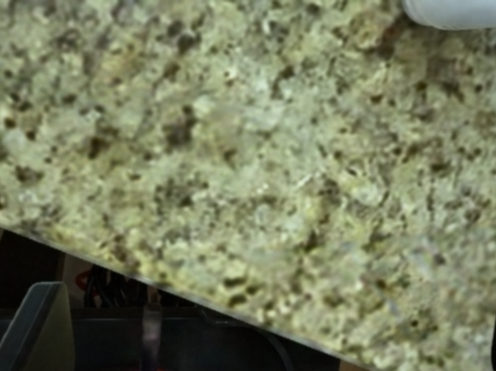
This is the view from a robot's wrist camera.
[INFO] the spot at (433, 17) forward offset from the gripper tips along the gripper's axis: 216 millimetres
[INFO] the spot at (426, 20) approach depth from fingertips: 230 millimetres
[INFO] required lateral move for the spot at (426, 20): right
